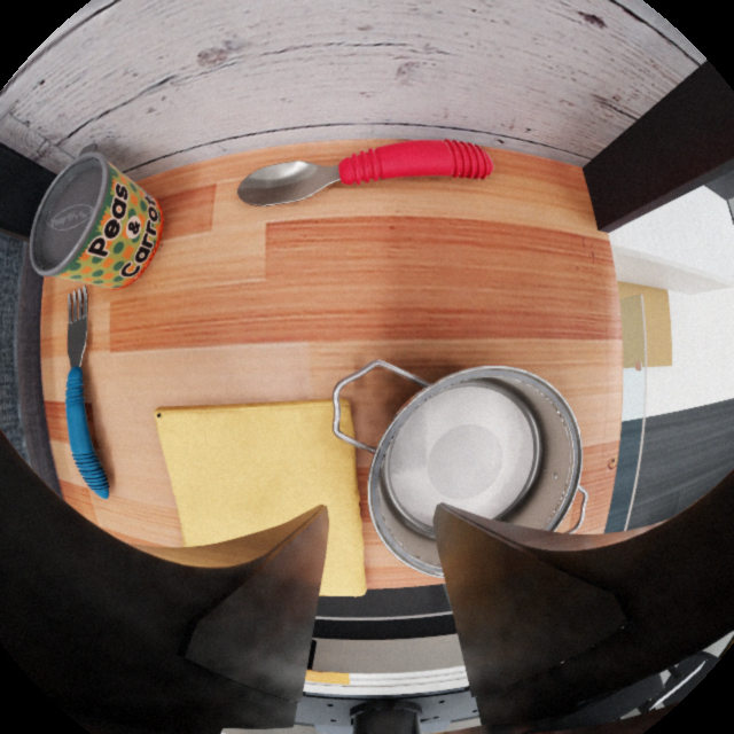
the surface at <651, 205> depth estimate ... 102 mm
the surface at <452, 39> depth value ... 73 mm
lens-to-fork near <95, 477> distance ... 141 mm
